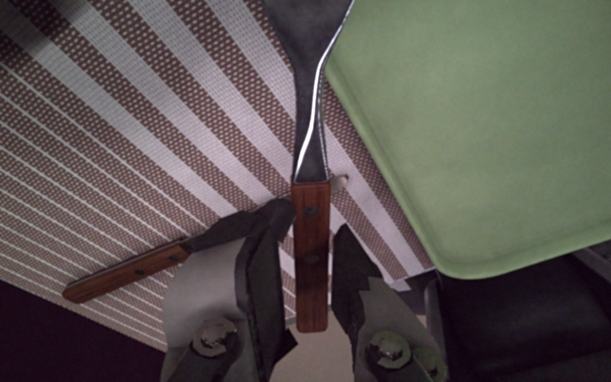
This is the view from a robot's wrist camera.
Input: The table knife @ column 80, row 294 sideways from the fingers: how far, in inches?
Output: left: 5.7 in
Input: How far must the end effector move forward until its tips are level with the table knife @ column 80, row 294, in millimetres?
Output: 50 mm
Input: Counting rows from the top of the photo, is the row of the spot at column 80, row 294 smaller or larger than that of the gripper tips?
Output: larger
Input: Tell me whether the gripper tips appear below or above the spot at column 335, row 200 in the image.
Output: below
